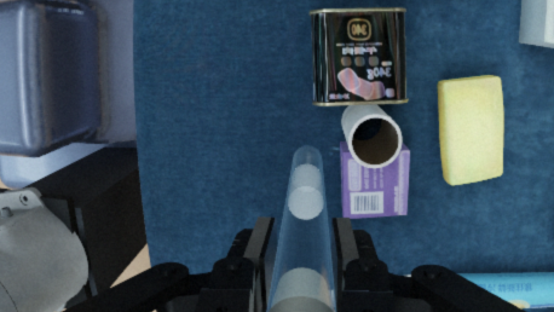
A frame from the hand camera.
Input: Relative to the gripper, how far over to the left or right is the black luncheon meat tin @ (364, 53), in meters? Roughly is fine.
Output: 0.05 m to the right
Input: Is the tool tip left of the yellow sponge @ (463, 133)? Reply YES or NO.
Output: YES
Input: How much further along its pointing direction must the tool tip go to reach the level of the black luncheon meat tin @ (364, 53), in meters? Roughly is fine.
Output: approximately 0.25 m
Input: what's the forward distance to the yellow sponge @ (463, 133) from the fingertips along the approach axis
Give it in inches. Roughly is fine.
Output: approximately 10 in
